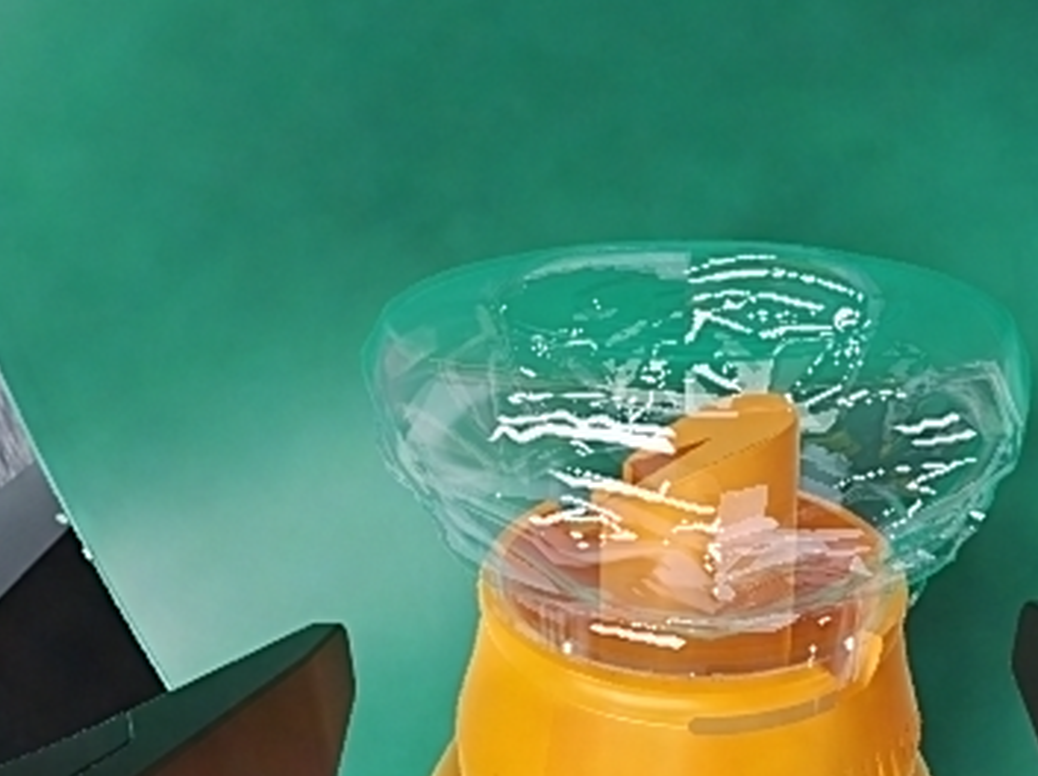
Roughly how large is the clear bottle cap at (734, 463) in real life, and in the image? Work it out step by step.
True size ≈ 4.9 cm
Edge pixels: (379, 451), (1011, 473)
Apparent size = √((1011 − 379)² + (473 − 451)²) = 632 px
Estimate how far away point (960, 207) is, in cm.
11.1
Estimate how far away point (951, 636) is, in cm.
14.1
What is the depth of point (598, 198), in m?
0.113
